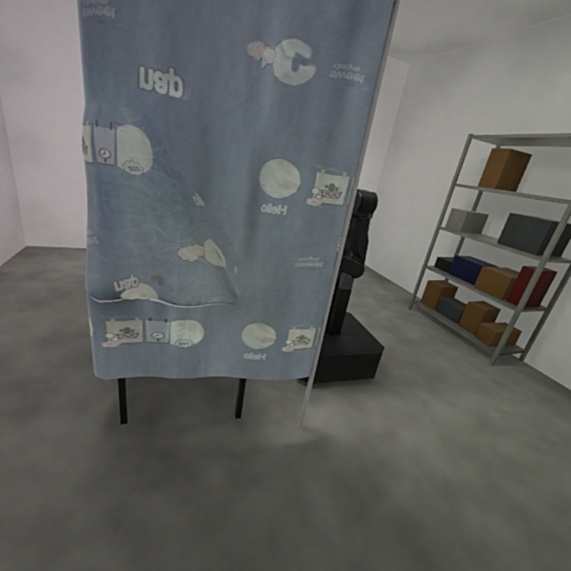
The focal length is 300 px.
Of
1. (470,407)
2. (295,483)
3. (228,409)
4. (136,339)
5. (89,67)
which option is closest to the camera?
(89,67)

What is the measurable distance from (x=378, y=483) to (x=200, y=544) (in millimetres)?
806

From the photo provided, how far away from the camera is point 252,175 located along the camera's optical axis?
42.44 inches

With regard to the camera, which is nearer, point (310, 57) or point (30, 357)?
point (310, 57)

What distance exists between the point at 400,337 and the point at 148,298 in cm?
226.6

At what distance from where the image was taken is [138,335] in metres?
1.233

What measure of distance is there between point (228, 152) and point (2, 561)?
1500 mm

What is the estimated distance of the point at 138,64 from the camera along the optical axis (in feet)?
2.792

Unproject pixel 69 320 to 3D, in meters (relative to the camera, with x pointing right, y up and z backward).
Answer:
(-1.565, -0.255, -2.178)

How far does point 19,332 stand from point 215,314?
1.627m

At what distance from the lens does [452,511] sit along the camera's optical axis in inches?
52.40

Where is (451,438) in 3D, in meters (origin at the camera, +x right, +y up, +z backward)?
(0.948, -0.876, -1.723)

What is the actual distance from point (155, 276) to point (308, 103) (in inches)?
31.93

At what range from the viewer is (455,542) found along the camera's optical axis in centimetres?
121.7

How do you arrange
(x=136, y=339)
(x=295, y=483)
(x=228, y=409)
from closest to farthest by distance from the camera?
(x=136, y=339)
(x=295, y=483)
(x=228, y=409)

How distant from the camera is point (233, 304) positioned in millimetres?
1260

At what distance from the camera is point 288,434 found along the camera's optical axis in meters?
1.567

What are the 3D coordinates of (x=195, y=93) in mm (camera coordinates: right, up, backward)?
(-270, 578, -905)

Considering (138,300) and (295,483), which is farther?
(295,483)

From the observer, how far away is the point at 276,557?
107.5cm

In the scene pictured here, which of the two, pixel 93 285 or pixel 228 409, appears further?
pixel 228 409

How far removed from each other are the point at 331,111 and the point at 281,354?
993mm

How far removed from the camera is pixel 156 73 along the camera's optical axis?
2.822 ft
